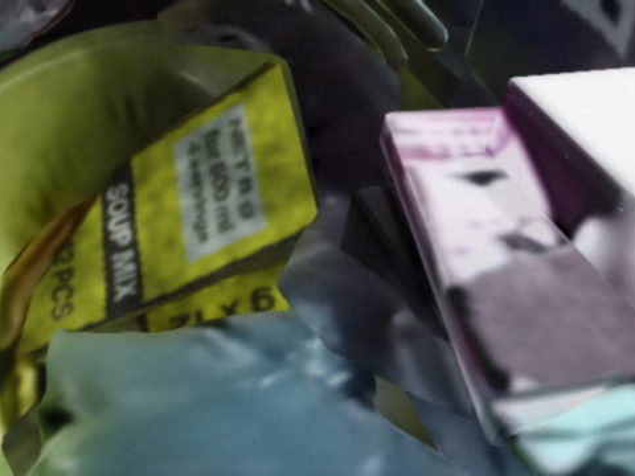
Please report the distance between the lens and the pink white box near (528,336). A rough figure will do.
20 cm.
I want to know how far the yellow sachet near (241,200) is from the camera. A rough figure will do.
31 cm.
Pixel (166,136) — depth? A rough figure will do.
34 cm.
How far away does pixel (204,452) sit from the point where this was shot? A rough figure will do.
18 cm.
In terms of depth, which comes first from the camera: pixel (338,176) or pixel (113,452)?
Pixel (113,452).
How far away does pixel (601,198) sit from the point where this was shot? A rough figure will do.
21 cm.
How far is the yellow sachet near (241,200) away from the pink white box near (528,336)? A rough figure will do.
13 cm.
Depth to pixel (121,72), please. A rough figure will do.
37 cm.
